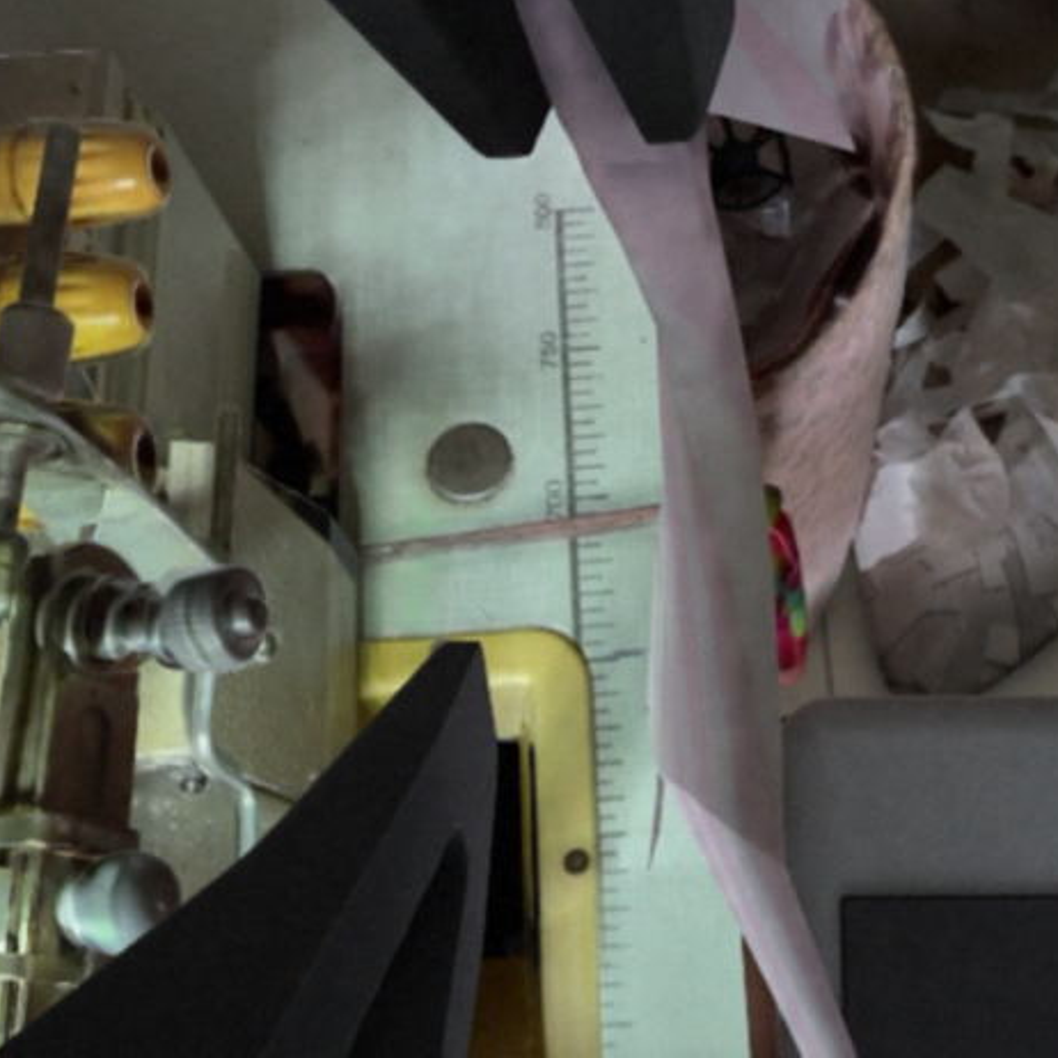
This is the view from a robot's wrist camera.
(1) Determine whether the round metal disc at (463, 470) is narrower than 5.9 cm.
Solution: yep
